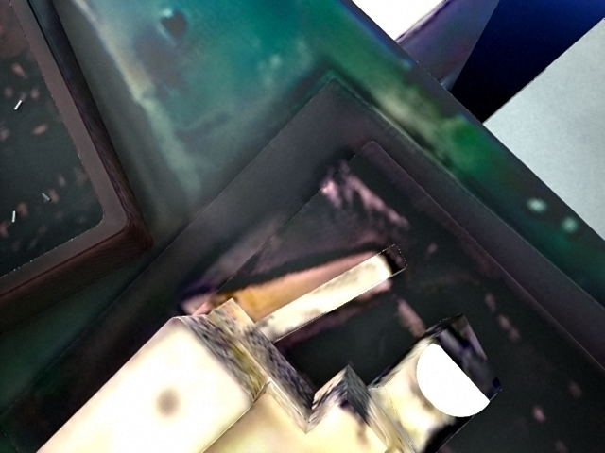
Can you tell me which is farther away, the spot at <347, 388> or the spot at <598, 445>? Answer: The spot at <598, 445>.
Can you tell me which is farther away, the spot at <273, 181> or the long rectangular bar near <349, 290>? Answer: The spot at <273, 181>.
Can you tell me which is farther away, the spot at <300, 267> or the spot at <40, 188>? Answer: The spot at <40, 188>.
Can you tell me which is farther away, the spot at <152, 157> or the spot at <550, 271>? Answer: The spot at <152, 157>.
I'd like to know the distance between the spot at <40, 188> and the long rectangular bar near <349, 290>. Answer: 0.188 m.
